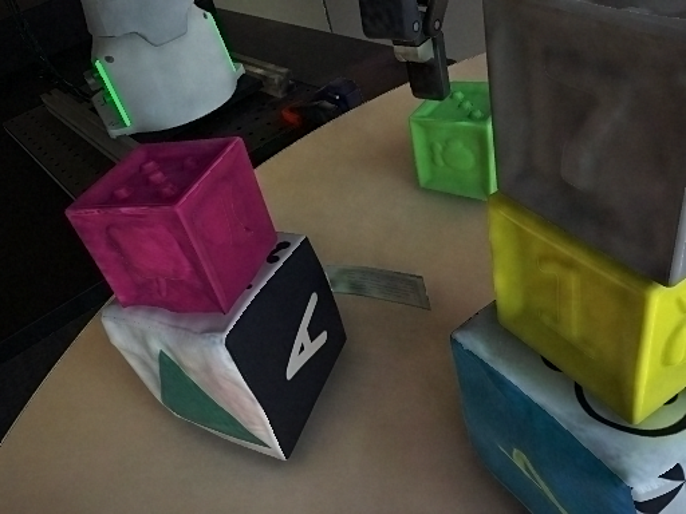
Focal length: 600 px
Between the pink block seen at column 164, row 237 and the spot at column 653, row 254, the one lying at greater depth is the pink block seen at column 164, row 237.
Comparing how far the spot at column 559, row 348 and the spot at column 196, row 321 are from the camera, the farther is the spot at column 196, row 321.
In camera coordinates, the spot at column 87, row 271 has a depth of 0.561 meters.
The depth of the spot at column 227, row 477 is 0.278 meters.
